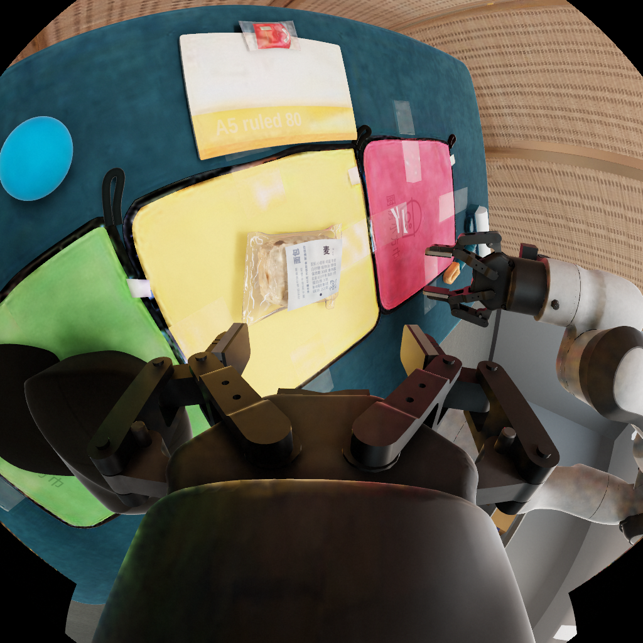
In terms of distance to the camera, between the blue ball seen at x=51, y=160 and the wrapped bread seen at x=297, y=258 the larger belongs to the wrapped bread.
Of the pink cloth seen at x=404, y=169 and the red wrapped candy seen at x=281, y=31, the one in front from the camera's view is the red wrapped candy.
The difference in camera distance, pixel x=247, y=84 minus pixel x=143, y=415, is 126 mm.
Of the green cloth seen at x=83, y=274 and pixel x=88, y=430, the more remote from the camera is the green cloth seen at x=83, y=274.
